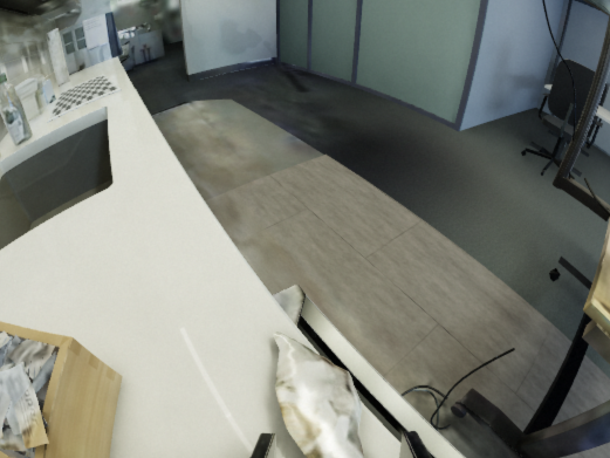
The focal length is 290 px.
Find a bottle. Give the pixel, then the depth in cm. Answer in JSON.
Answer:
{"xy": [21, 129], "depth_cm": 53.8}

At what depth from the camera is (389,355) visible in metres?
1.013

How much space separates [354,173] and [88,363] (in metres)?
1.901

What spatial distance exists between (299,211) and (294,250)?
0.293 meters

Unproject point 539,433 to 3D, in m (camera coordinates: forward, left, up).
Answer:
(0.497, -0.662, -0.585)

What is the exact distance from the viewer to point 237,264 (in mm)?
240

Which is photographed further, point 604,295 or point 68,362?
point 604,295

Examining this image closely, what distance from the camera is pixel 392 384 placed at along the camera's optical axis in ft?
3.036

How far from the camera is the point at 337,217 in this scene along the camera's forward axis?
1.598m

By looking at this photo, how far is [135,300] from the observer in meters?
0.211

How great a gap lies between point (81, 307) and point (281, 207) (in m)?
1.473

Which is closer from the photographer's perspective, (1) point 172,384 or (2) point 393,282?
(1) point 172,384

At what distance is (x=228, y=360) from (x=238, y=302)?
46 mm

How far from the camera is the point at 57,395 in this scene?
97mm

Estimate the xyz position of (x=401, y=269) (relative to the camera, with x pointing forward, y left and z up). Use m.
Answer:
(1.320, -0.450, -0.192)

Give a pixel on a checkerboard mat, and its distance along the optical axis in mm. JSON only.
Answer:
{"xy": [72, 107], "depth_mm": 725}

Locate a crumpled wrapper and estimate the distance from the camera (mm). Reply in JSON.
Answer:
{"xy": [328, 414], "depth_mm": 136}

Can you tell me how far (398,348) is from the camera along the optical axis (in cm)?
103.2

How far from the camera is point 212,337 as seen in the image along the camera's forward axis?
19.0 cm

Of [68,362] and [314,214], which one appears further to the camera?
[314,214]
